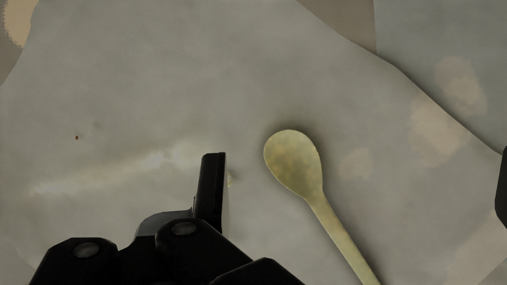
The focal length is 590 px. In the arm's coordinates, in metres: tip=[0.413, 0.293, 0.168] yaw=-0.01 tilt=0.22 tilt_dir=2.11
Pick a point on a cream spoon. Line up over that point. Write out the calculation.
Cream spoon: pixel (287, 150)
Spot straight below the gripper: (339, 76)
Error right in the picture ≈ -0.035 m
Error up in the picture ≈ -0.049 m
Picture right, in the arm's axes = (cos(yaw), sin(yaw)) = (cos(-0.01), sin(-0.01)) = (1.000, -0.010)
Picture up, in the arm's axes = (-sin(yaw), cos(yaw)) = (0.010, 1.000)
Move = error right × picture right + error up × picture up = -0.035 × (1.000, -0.010) + (-0.049) × (0.010, 1.000) = (-0.035, -0.049) m
Goal = tip + move = (0.413, 0.293) + (-0.035, -0.049) = (0.378, 0.244) m
Length of the move = √((-0.035)² + (-0.049)²) = 0.060 m
Lined up before the move (within 0.02 m)? 0.060 ≥ 0.02, so no
